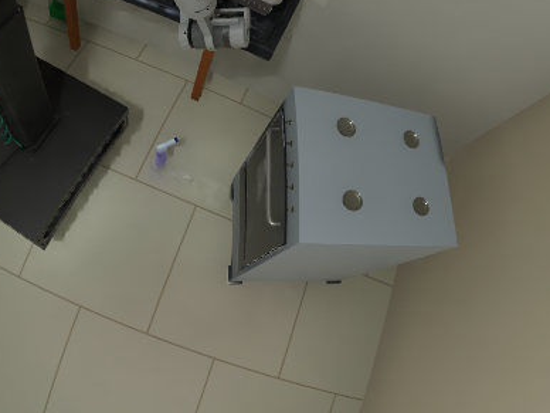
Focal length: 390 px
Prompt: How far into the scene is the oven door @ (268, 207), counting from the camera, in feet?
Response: 3.7 feet.

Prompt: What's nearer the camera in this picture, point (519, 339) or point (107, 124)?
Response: Point (519, 339).

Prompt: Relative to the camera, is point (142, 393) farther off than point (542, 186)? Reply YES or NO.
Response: YES.

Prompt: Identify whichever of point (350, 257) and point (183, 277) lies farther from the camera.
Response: Point (183, 277).

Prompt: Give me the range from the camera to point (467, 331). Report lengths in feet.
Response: 4.4 feet.

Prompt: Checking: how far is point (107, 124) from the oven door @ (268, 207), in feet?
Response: 2.3 feet.

